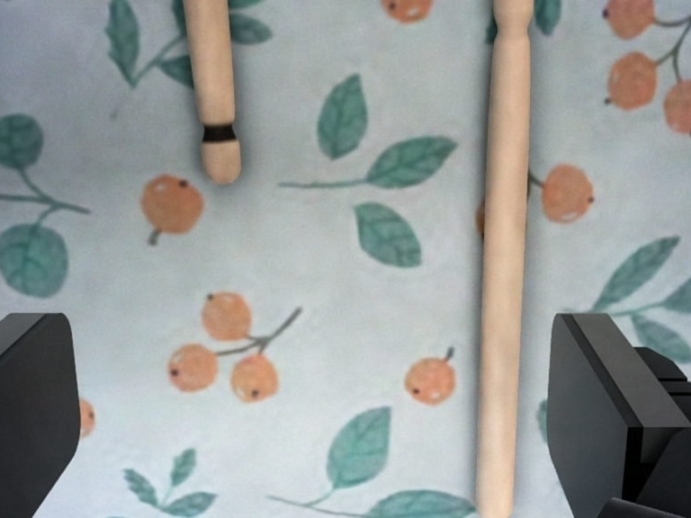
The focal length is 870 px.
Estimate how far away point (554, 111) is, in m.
0.355
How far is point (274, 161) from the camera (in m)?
0.356
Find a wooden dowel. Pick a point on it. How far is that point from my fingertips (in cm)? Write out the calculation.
Where the fingertips would meet: at (313, 375), depth: about 12.6 cm
Wooden dowel: at (491, 488), depth: about 38.4 cm
Ahead = object depth - fingertip depth = 38.4 - 12.6 = 25.8 cm
Right of the fingertips: about 5.9 cm
Down from the fingertips: about 8.5 cm
Distance = sqrt(ahead^2 + right^2 + down^2) = sqrt(25.8^2 + 5.9^2 + 8.5^2) = 27.8 cm
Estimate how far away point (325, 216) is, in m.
0.364
